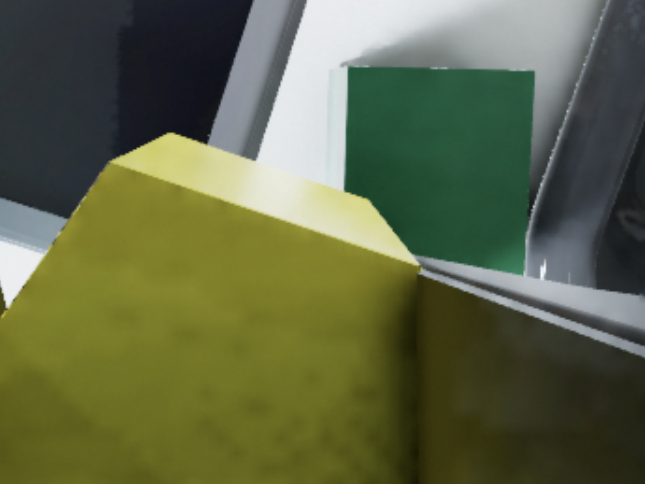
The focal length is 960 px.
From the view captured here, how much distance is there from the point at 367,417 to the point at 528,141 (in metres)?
0.072

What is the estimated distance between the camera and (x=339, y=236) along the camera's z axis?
0.238 feet

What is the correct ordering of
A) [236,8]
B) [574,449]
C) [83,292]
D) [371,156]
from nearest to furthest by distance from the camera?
[574,449]
[83,292]
[371,156]
[236,8]

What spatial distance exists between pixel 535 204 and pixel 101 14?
83mm

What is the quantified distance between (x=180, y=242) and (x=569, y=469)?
38 mm

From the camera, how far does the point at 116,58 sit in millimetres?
163

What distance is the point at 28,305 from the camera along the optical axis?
0.235 ft

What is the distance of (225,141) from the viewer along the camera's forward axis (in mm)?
167

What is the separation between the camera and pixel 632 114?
0.169 metres

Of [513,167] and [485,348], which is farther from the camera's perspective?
[513,167]

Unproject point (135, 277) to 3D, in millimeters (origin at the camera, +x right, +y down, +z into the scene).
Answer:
(-14, 3, 72)

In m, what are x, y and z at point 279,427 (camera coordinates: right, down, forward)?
(-0.003, 0.014, 0.074)

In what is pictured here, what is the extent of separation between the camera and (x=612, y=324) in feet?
0.127

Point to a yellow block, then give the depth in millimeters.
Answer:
(257, 393), 74 millimeters

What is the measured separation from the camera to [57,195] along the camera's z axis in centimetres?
16.7

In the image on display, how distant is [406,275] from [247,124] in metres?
0.099

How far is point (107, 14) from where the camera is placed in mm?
162

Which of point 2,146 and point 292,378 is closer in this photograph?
point 292,378
